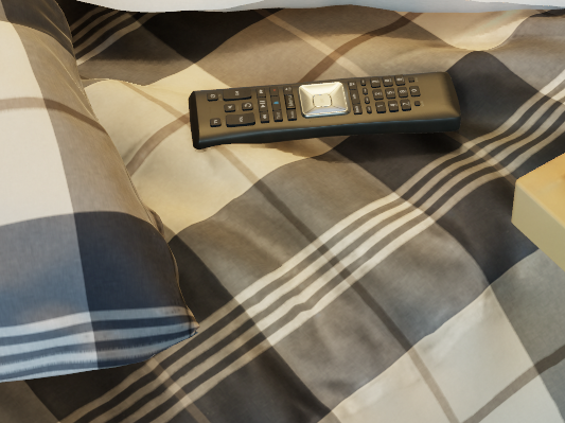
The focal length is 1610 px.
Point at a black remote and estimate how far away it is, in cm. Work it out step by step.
Pixel: (295, 115)
Endpoints: (189, 120), (457, 100)
Size in pixels = √((457 - 189)² + (120 - 100)²) = 269 px
True size ≈ 19.1 cm
Distance = focal length × true size / size in pixels = 1610 × 19.1 / 269 = 114.3 cm
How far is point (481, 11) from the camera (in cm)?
124.4
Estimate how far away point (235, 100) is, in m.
1.149
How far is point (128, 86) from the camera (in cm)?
117.8
